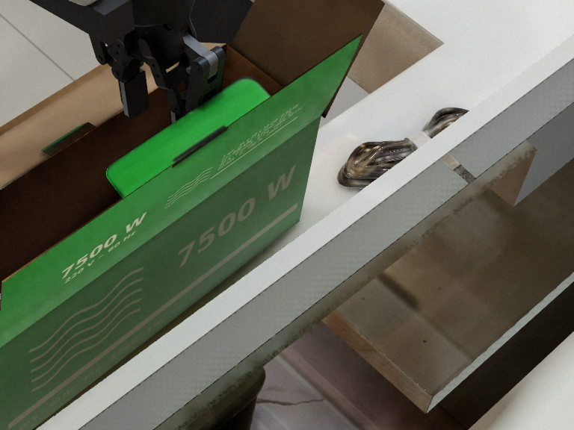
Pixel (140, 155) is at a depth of 0.94 meters.
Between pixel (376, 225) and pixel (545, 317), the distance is 1.24 meters.
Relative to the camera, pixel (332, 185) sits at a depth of 1.31 meters.
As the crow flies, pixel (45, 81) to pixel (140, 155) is 1.69 meters.
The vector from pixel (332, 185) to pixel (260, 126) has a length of 0.29 meters.
